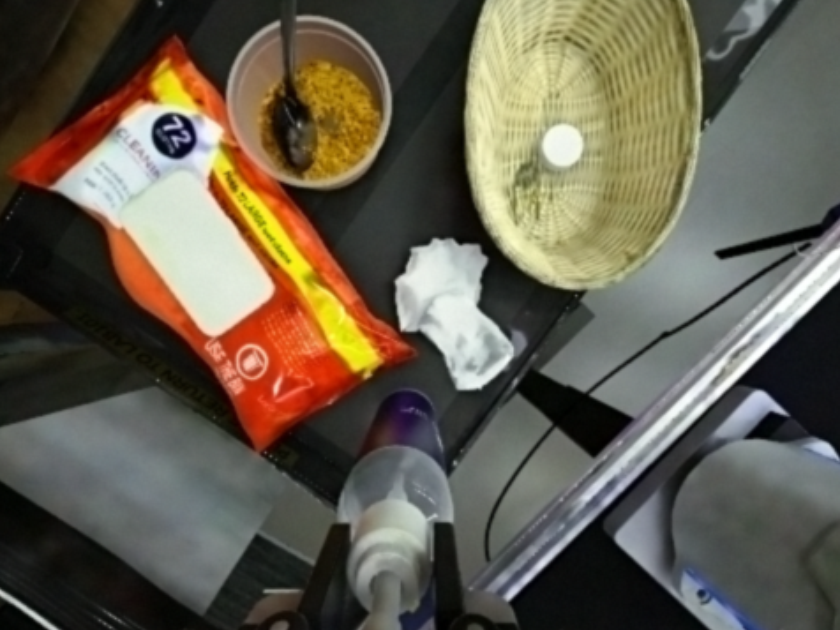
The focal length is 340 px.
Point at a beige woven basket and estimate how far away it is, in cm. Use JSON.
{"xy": [549, 53], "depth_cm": 27.8}
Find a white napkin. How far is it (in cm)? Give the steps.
Location: (447, 320)
Edges: (429, 245), (471, 389)
Size in pixels = √((471 − 429)² + (389 − 245)²) = 150 px
True size ≈ 12.6 cm
Depth = focal length × true size / size in pixels = 340 × 12.6 / 150 = 28.6 cm
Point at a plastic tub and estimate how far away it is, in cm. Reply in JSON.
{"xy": [313, 41], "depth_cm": 25.4}
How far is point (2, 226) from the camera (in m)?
0.272
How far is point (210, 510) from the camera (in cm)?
32.5
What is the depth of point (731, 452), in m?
0.296
